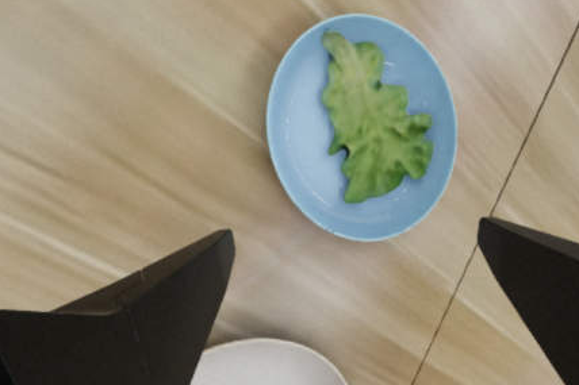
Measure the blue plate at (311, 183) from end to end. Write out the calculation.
Actual size ≈ 19.6 cm
Edges: (361, 13), (361, 241)
Size in the image = 241 - 13 = 228 px
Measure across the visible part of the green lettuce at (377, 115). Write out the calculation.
Actual size ≈ 14.3 cm
Edges: (368, 41), (387, 193)
Size in the image = sqrt((387 - 368)^2 + (193 - 41)^2) = 153 px
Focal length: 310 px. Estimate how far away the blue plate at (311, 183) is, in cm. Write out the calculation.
Depth = focal length * actual size / size in the image = 310 * 19.6 / 228 = 26.6 cm
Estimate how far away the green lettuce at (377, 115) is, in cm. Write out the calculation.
Depth = focal length * actual size / size in the image = 310 * 14.3 / 153 = 29.0 cm
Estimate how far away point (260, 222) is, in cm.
26.5
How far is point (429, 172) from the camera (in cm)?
32.2
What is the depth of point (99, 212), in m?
0.217
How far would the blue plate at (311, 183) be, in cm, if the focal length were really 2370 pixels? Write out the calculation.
Depth = focal length * actual size / size in the image = 2370 * 19.6 / 228 = 203.7 cm
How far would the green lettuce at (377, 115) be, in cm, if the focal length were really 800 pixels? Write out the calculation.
Depth = focal length * actual size / size in the image = 800 * 14.3 / 153 = 74.8 cm
